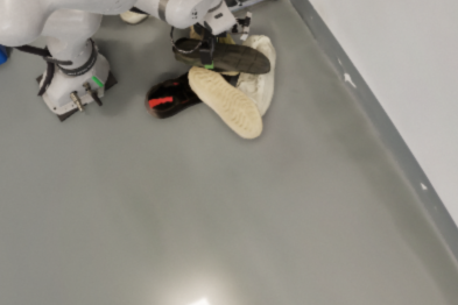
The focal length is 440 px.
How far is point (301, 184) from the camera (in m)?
1.16
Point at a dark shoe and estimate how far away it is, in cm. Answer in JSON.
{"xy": [234, 62], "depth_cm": 117.9}
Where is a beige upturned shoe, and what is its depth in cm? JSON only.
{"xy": [230, 106], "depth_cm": 117.6}
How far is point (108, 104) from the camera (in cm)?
120.8
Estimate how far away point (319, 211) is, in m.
1.14
